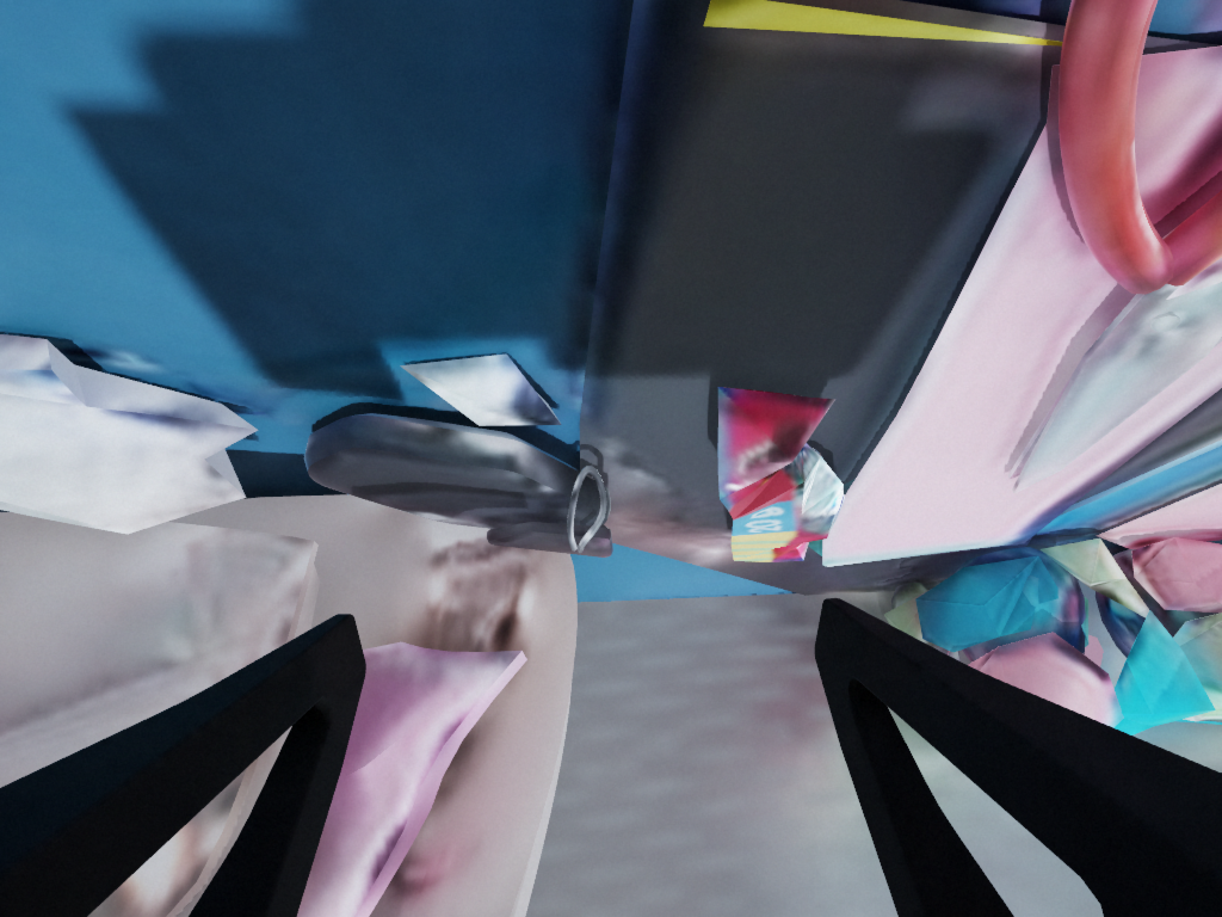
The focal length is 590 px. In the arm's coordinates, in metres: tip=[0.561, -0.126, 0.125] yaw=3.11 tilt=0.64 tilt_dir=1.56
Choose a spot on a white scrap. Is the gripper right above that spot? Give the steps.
White scrap: pixel (495, 394)
Where the gripper would land: (581, 354)
Gap right in the image ≈ -0.021 m
Gap up in the image ≈ -0.007 m
Image right, in the arm's axes = (cos(yaw), sin(yaw)) = (cos(3.11), sin(3.11)) = (-1.000, 0.032)
Image up, in the arm's axes = (-sin(yaw), cos(yaw)) = (-0.032, -1.000)
Move = gap right × image right + gap up × image up = -0.021 × (-1.000, 0.032) + (-0.007) × (-0.032, -1.000) = (0.021, 0.006) m
Target = tip + move = (0.561, -0.126) + (0.021, 0.006) = (0.582, -0.120) m
Distance to move = √(0.021² + 0.006²) = 0.022 m
Lined up (within 0.02 m)? 0.022 ≥ 0.02, so no
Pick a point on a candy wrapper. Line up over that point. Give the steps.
Candy wrapper: pixel (759, 498)
Where the gripper would land: (581, 354)
Gap right in the image ≈ 0.051 m
Gap up in the image ≈ -0.046 m
Image right, in the arm's axes = (cos(yaw), sin(yaw)) = (cos(3.11), sin(3.11)) = (-1.000, 0.032)
Image up, in the arm's axes = (-sin(yaw), cos(yaw)) = (-0.032, -1.000)
Move = gap right × image right + gap up × image up = 0.051 × (-1.000, 0.032) + (-0.046) × (-0.032, -1.000) = (-0.050, 0.048) m
Target = tip + move = (0.561, -0.126) + (-0.050, 0.048) = (0.511, -0.078) m
Distance to move = √((-0.050)² + 0.048²) = 0.069 m
Lined up to begin with (within 0.02 m)? 0.069 ≥ 0.02, so no
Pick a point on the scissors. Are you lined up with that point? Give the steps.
Scissors: pixel (1183, 305)
Where the gripper would land: (581, 354)
Gap right in the image ≈ 0.123 m
Gap up in the image ≈ 0.024 m
Image right, in the arm's axes = (cos(yaw), sin(yaw)) = (cos(3.11), sin(3.11)) = (-1.000, 0.032)
Image up, in the arm's axes = (-sin(yaw), cos(yaw)) = (-0.032, -1.000)
Move = gap right × image right + gap up × image up = 0.123 × (-1.000, 0.032) + 0.024 × (-0.032, -1.000) = (-0.124, -0.020) m
Target = tip + move = (0.561, -0.126) + (-0.124, -0.020) = (0.437, -0.146) m
Distance to move = √((-0.124)² + (-0.020)²) = 0.126 m
Lined up (within 0.02 m)? 0.126 ≥ 0.02, so no
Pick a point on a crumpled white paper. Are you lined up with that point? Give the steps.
Crumpled white paper: pixel (61, 436)
Where the gripper would land: (581, 354)
Gap right in the image ≈ -0.114 m
Gap up in the image ≈ 0.001 m
Image right, in the arm's axes = (cos(yaw), sin(yaw)) = (cos(3.11), sin(3.11)) = (-1.000, 0.032)
Image up, in the arm's axes = (-sin(yaw), cos(yaw)) = (-0.032, -1.000)
Move = gap right × image right + gap up × image up = -0.114 × (-1.000, 0.032) + 0.001 × (-0.032, -1.000) = (0.114, -0.005) m
Target = tip + move = (0.561, -0.126) + (0.114, -0.005) = (0.675, -0.131) m
Distance to move = √(0.114² + (-0.005)²) = 0.114 m
Lined up (within 0.02 m)? 0.114 ≥ 0.02, so no
